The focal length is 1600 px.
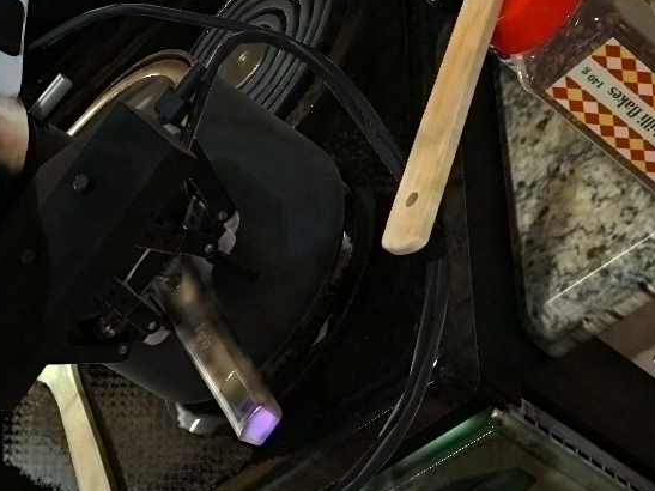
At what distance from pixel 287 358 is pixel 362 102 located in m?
0.30

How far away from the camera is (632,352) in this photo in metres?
0.90

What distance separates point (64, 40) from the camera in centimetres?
138.2

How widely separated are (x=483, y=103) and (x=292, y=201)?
16.8 centimetres

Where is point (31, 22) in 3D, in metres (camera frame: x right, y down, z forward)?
(-0.255, -0.193, 1.371)

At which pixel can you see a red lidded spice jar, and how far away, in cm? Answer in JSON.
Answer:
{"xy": [650, 129], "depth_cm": 76.7}

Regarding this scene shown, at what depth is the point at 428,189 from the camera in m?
0.69

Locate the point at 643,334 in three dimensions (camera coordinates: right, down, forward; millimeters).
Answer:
(176, 50, 893)

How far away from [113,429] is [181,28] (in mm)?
392

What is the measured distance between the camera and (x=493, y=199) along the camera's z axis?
91.2 cm

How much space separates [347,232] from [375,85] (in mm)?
93

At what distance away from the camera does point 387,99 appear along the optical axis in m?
0.96

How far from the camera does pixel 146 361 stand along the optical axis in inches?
34.22

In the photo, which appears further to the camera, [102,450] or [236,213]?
[102,450]

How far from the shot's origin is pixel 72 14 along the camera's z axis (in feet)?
4.47

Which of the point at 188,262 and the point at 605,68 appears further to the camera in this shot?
the point at 188,262

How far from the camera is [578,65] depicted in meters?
0.74

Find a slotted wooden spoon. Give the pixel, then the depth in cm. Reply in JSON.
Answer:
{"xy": [72, 402], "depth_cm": 106.5}

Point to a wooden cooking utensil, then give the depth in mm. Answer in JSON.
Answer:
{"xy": [412, 222], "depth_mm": 685}

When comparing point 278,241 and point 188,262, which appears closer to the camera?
point 188,262
